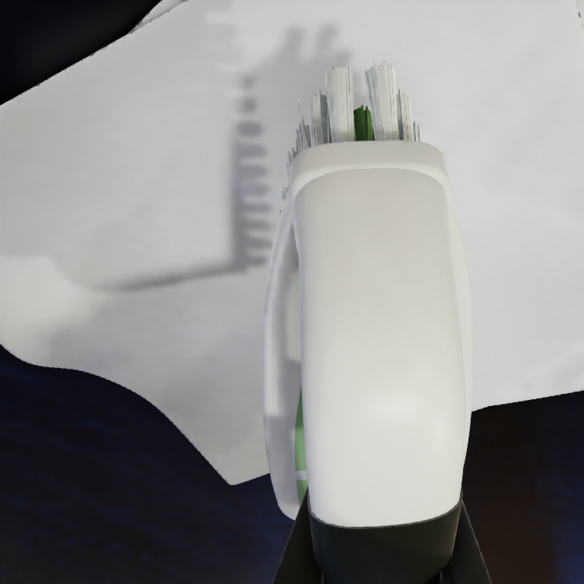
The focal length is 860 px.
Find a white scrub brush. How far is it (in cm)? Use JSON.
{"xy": [388, 444], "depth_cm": 9.9}
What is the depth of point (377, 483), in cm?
10.1
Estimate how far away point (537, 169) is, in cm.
19.6
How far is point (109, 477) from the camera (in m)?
0.337
